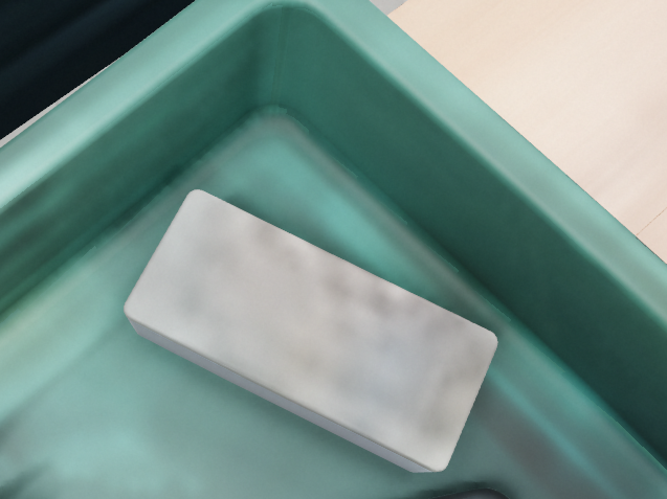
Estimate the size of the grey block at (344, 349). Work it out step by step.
True span ≈ 12.2 cm
Edge pixels: (152, 255), (470, 410)
Span in the image = √((470 - 152)² + (410 - 255)²) = 354 px
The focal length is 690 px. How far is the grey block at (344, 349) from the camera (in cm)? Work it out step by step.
Depth = focal length · true span / span in the image = 690 · 12.2 / 354 = 23.8 cm
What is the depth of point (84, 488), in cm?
25.4
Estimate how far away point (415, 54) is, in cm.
22.1
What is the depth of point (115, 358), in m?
0.267
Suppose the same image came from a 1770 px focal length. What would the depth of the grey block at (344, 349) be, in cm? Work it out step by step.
Depth = focal length · true span / span in the image = 1770 · 12.2 / 354 = 61.0 cm
